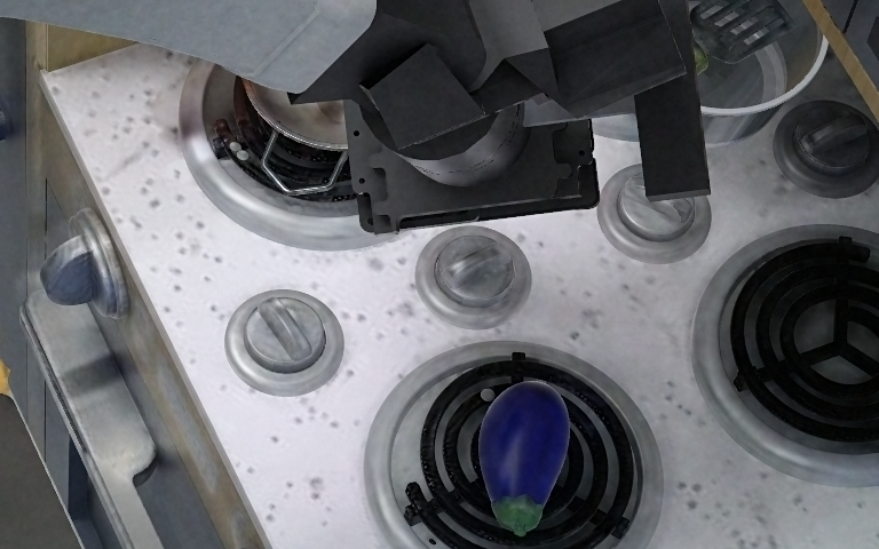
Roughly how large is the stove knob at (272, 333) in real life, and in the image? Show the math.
Physical size ≈ 3.6 cm
Endpoints: (243, 332), (323, 337)
Size in pixels = sqrt((323 - 243)^2 + (337 - 332)^2) = 80 px
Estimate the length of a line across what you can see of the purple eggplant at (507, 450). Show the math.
Physical size ≈ 3.8 cm
Endpoints: (478, 441), (560, 469)
Size in pixels = sqrt((560 - 478)^2 + (469 - 441)^2) = 87 px
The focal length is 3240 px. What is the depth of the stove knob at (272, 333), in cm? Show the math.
Distance = focal length * physical size / size in pixels = 3240 * 3.6 / 80 = 145.8 cm
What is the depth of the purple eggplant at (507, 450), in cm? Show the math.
Distance = focal length * physical size / size in pixels = 3240 * 3.8 / 87 = 141.5 cm
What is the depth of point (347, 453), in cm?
144.4
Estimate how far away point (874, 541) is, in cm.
145.0
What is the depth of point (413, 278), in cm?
149.5
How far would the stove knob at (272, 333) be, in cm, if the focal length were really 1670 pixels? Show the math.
Distance = focal length * physical size / size in pixels = 1670 * 3.6 / 80 = 75.2 cm
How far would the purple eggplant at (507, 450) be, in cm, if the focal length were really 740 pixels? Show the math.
Distance = focal length * physical size / size in pixels = 740 * 3.8 / 87 = 32.3 cm
